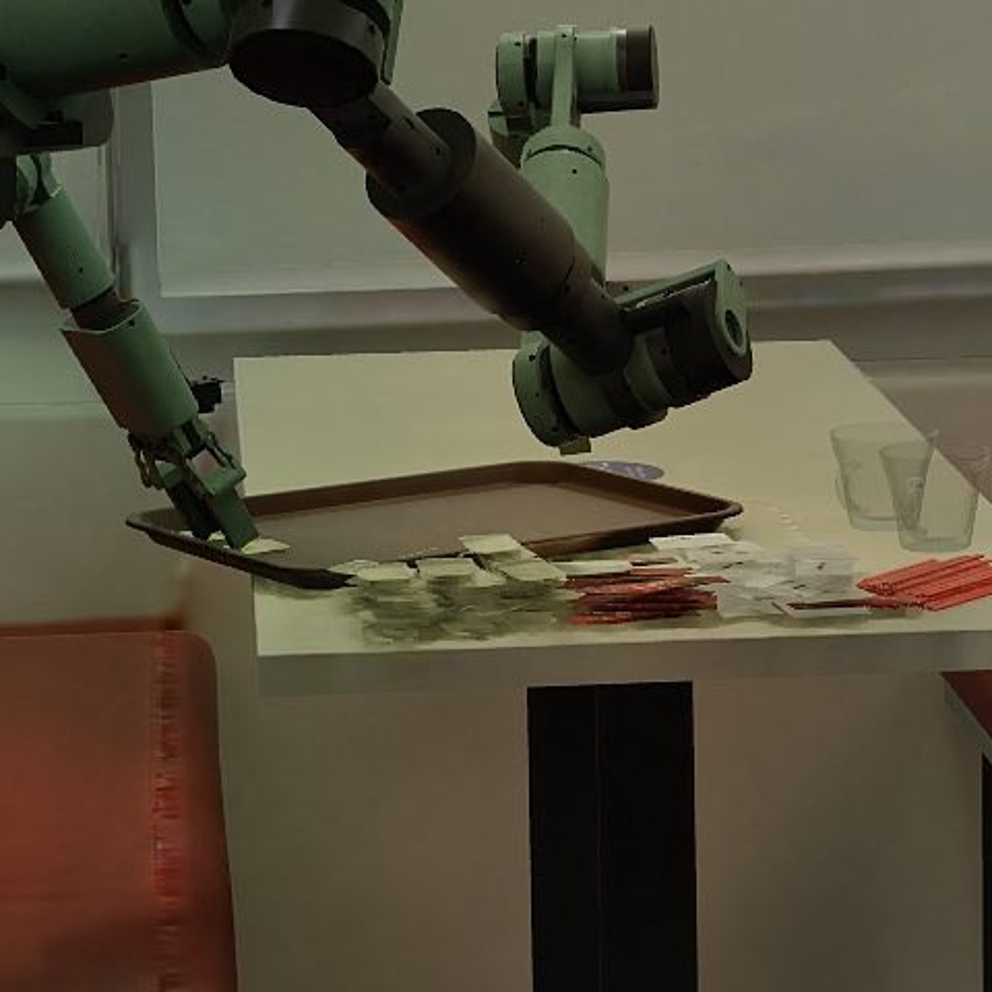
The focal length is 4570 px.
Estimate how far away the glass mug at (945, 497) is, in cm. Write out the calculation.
Actual size: about 6.7 cm
Edges: (891, 497), (979, 497)
Apparent size = 979 - 891 = 88 px
Depth = focal length * actual size / apparent size = 4570 * 6.7 / 88 = 347.9 cm
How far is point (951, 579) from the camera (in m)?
3.346
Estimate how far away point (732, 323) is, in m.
2.795
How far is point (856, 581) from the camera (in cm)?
324.6
